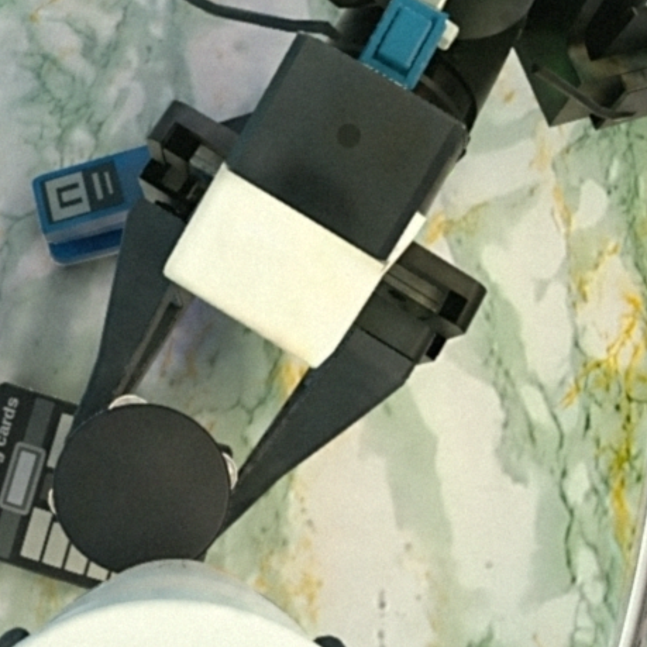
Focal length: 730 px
The estimated depth of the surface at (385, 350) from the camera is 18.4 centimeters.
The distance from the surface at (385, 350) to the surface at (433, 574) is 16.0 centimeters.
The estimated distance from the surface at (265, 413) to the surface at (0, 41) is 21.8 centimeters.
Of the surface at (433, 574) and the surface at (172, 271), the more remote from the camera is the surface at (433, 574).
